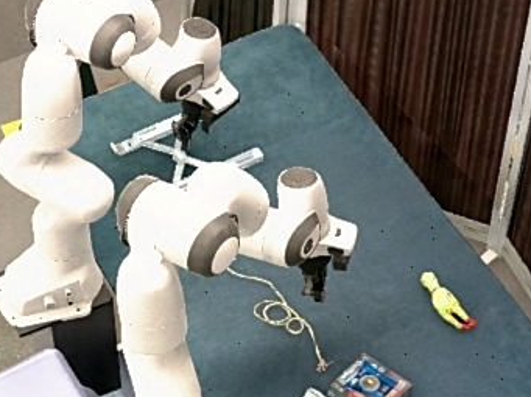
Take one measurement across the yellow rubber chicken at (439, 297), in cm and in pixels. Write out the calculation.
Physical size ≈ 14.3 cm
Endpoints: (421, 278), (467, 328)
Size in the image = √((467 − 421)² + (328 − 278)²) = 68 px
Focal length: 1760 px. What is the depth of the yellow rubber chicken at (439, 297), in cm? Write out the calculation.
Depth = focal length × physical size / size in the image = 1760 × 14.3 / 68 = 370.1 cm
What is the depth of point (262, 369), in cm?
348.0
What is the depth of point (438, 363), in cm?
346.2
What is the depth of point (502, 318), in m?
3.518
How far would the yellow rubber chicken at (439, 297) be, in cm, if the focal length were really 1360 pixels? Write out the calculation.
Depth = focal length × physical size / size in the image = 1360 × 14.3 / 68 = 286.0 cm
